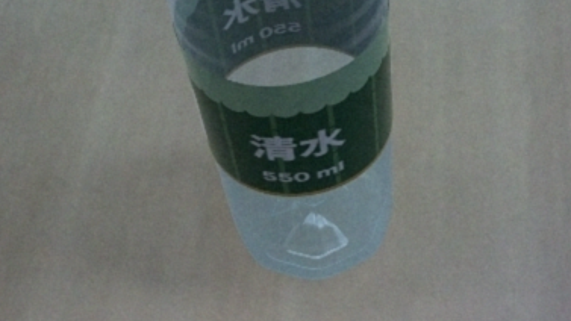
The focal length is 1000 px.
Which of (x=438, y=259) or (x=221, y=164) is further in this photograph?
(x=438, y=259)

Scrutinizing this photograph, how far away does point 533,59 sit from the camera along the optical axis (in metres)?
0.429

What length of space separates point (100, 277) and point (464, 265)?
13.9 centimetres

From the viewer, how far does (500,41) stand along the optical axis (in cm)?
43.7

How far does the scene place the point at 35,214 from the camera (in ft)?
1.346

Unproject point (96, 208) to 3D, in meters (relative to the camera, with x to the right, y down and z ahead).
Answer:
(-0.077, 0.019, 0.409)

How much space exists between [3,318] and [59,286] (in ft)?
0.077

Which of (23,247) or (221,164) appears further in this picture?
(23,247)

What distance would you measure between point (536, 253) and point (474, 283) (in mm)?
27

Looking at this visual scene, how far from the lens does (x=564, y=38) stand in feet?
1.423

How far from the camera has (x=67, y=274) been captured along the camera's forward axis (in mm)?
392

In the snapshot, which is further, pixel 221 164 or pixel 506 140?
pixel 506 140

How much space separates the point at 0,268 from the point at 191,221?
0.251 feet

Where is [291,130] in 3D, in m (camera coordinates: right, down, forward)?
(0.002, -0.009, 0.295)

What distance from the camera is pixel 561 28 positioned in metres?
0.437

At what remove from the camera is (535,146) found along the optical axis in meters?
0.402

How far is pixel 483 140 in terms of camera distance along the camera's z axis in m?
0.407
